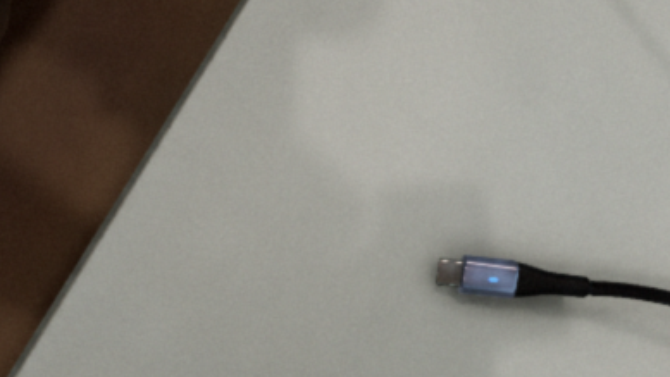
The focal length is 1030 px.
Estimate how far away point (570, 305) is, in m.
0.310
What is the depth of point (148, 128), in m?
1.009
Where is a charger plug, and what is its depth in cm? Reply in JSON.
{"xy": [495, 283], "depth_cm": 29.1}
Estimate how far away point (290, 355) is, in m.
0.275
